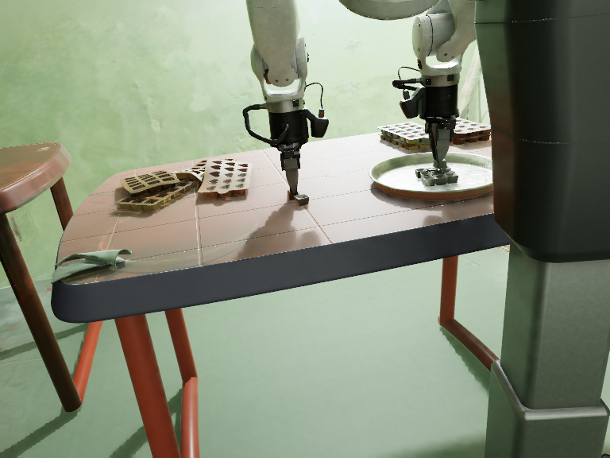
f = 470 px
Of the cloth at pixel (70, 267) and the square mold at pixel (413, 130), the one sitting further away is the square mold.
Of the brown heart cavity mold at pixel (240, 174) and pixel (101, 32), the one sitting further away is pixel (101, 32).
Of pixel (241, 198) and pixel (565, 11), the one sitting further away is pixel (241, 198).
Of the empty mold at pixel (163, 177) and pixel (372, 101), the one sitting further away is pixel (372, 101).
Of pixel (227, 85) and pixel (190, 196), the one sitting further away is pixel (227, 85).
Pixel (245, 277) appears at a camera distance of 76 centimetres.
